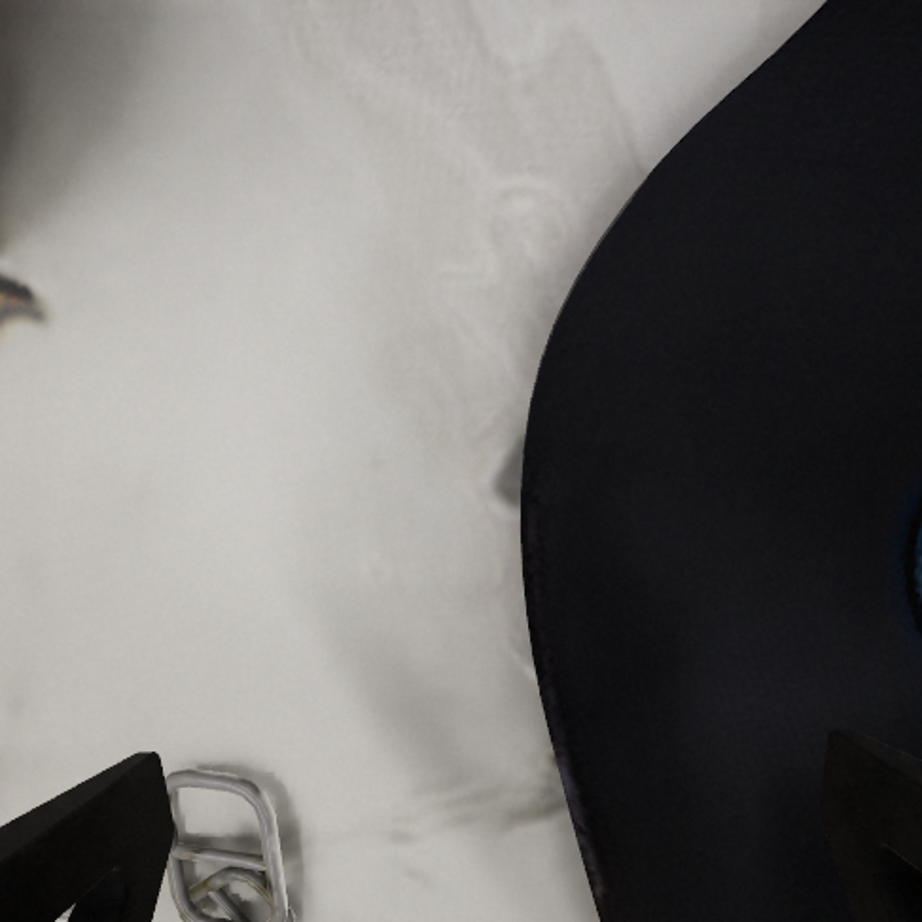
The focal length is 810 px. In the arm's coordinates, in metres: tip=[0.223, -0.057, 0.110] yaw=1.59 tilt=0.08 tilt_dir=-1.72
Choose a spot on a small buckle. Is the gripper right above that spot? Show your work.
Small buckle: at (265, 811)
Where the gripper would land: (501, 658)
Error right in the image ≈ -0.044 m
Error up in the image ≈ -0.029 m
Image right, in the arm's axes = (cos(yaw), sin(yaw)) = (cos(1.59), sin(1.59)) = (-0.019, 1.000)
Image up, in the arm's axes = (-sin(yaw), cos(yaw)) = (-1.000, -0.019)
Move = error right × image right + error up × image up = -0.044 × (-0.019, 1.000) + (-0.029) × (-1.000, -0.019) = (0.030, -0.043) m
New position = tip + move = (0.223, -0.057) + (0.030, -0.043) = (0.253, -0.100) m
Distance to move = √(0.030² + (-0.043)²) = 0.052 m
Lined up (within 0.02 m)? 0.052 ≥ 0.02, so no
